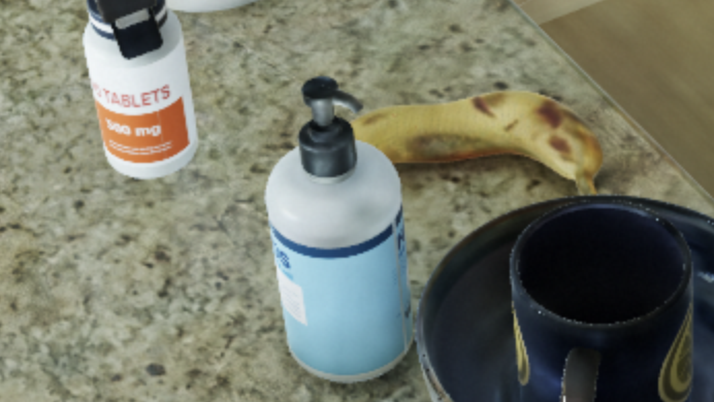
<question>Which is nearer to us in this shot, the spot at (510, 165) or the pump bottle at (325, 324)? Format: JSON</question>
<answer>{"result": "pump bottle at (325, 324)"}</answer>
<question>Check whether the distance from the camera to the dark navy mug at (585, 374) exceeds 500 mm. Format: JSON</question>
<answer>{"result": true}</answer>
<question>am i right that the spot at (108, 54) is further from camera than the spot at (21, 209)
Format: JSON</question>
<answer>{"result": false}</answer>
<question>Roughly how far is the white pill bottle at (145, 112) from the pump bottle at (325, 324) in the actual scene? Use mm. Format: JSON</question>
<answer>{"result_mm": 142}</answer>
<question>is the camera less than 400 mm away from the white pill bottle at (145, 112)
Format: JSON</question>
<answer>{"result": false}</answer>
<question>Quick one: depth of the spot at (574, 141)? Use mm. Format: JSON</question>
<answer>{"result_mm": 1044}</answer>
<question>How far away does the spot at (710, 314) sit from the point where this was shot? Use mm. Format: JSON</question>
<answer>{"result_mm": 948}</answer>
